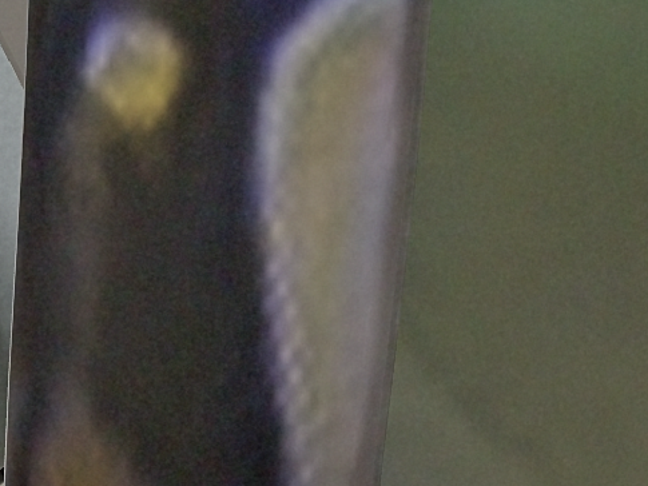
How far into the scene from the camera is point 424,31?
0.345 ft

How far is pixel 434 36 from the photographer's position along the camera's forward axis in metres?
0.25

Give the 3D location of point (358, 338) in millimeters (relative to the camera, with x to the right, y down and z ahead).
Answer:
(2, 6, 101)

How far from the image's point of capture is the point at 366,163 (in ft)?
0.33

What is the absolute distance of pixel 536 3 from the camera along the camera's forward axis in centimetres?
24.8

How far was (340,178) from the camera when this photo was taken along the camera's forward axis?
0.10m

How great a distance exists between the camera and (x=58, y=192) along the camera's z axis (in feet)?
0.33

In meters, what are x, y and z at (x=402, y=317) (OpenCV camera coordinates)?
(0.013, 0.013, 0.256)

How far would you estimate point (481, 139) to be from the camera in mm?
251

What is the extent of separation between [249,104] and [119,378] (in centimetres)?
2.1

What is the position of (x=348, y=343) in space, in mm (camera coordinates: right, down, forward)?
(2, 7, 100)

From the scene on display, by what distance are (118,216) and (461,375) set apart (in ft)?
0.53

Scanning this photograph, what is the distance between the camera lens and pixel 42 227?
10.2 cm

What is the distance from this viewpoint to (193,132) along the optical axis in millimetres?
99
